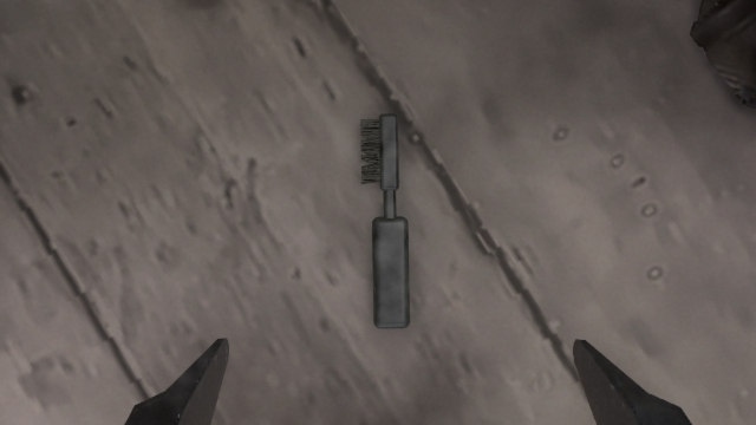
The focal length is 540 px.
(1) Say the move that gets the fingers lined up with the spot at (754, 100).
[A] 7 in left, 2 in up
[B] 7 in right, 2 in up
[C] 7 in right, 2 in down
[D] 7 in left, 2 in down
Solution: [B] 7 in right, 2 in up
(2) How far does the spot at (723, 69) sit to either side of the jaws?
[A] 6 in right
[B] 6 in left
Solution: [A] 6 in right
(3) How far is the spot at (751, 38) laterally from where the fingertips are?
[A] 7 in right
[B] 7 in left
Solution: [A] 7 in right
